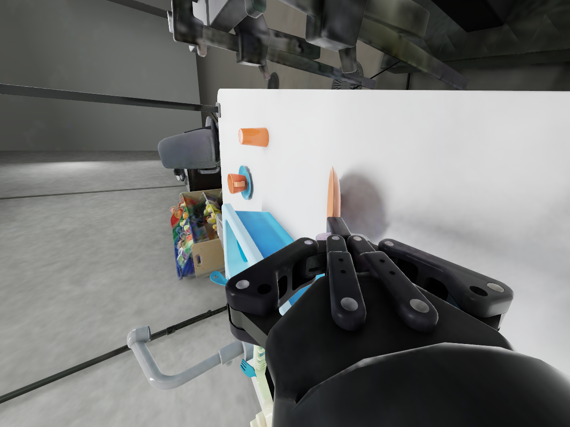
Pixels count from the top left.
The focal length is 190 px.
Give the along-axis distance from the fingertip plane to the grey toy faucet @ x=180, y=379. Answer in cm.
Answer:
About 5.6 centimetres
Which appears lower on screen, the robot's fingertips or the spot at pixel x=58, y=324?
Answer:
The spot at pixel x=58, y=324
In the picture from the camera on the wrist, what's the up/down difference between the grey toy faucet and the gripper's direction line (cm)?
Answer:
30.3 centimetres down
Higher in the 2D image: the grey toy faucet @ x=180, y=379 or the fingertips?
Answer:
The fingertips
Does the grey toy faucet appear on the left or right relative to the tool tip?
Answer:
Left
